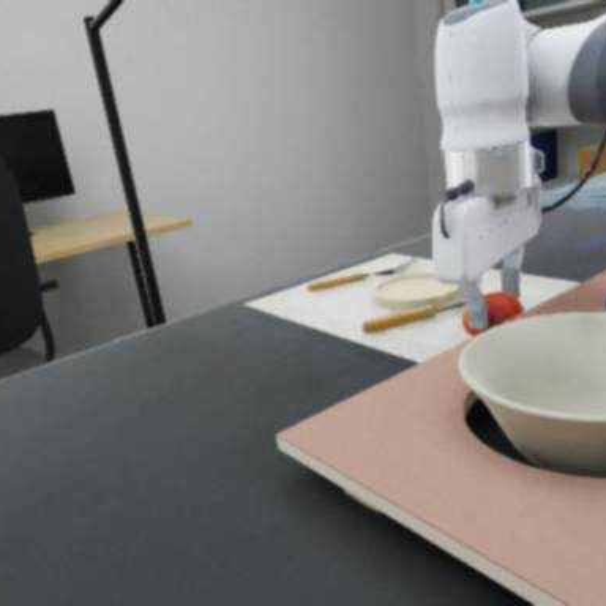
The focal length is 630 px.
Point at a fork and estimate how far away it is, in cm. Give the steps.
Position in the image: (352, 278)
Edge pixels: (307, 288), (414, 263)
Size in the image = √((414 − 307)² + (288 − 263)²) = 110 px
Real size ≈ 17.9 cm
Distance from the camera = focal length × real size / size in the image = 630 × 17.9 / 110 = 102.5 cm
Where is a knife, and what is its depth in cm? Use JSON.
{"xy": [395, 317], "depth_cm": 77.6}
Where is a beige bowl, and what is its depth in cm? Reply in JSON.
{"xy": [532, 368], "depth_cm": 51.6}
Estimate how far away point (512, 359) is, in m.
0.51
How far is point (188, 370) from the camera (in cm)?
74.5
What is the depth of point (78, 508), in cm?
49.9
